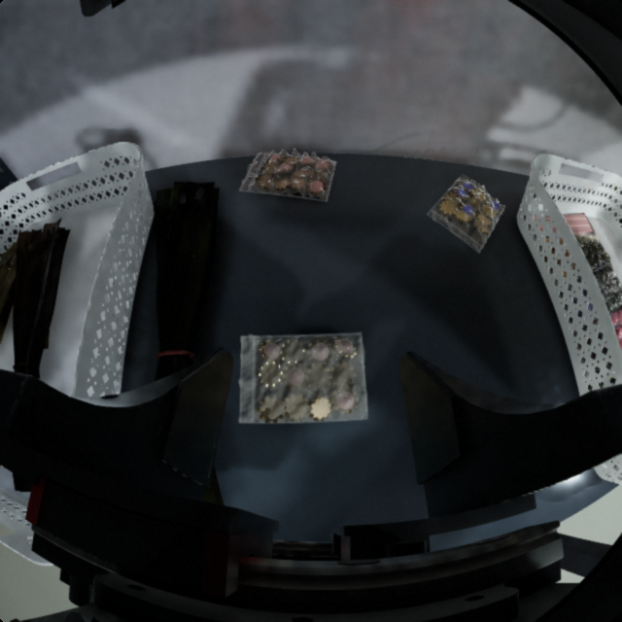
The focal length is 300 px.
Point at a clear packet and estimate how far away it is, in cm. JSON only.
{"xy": [337, 384], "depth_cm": 17.9}
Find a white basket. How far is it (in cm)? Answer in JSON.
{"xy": [72, 339], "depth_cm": 19.8}
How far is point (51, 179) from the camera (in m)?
0.261
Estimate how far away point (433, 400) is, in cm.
10.0
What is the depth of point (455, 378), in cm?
10.0
